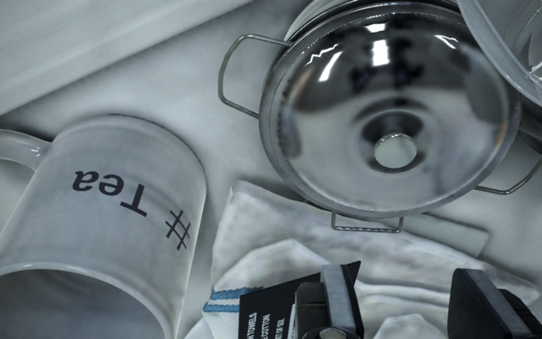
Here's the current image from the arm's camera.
The real-world distance between the metal pot at <315, 33> and the pot lid at <444, 101> is approximately 51 mm.
The depth of the metal pot at <315, 33> is 209 mm.
A straight line from pixel <44, 224> to pixel <240, 220> would be 98 mm long.
Along the camera's viewing axis, pixel <441, 313> is 314 mm out.
